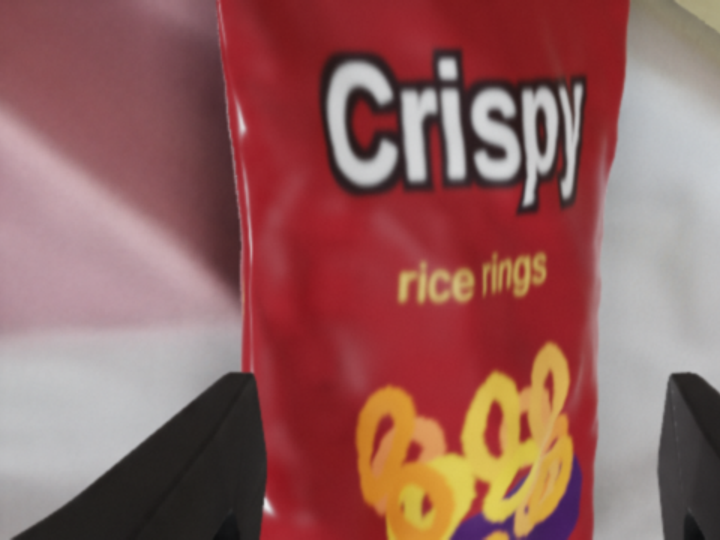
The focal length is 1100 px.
**Along the gripper's pointing direction, would the spot at (513, 287) lie beyond a 20 centimeters advance?**
No

**Looking at the image, is the spot at (519, 386) situated on the gripper's left or right? Answer in a sentence.**
Pretty sure it's right.

**The spot at (519, 386): still ahead of the fingertips after they advance 20 centimeters in the direction they face?**
No

**you're the gripper. is the spot at (387, 423) less than 8 centimeters from your fingertips?**
No

**Which direction and how far sideways to align the fingertips with the spot at (513, 287)? Give it in cm. Tell me briefly.**
1.0 centimeters right, approximately.

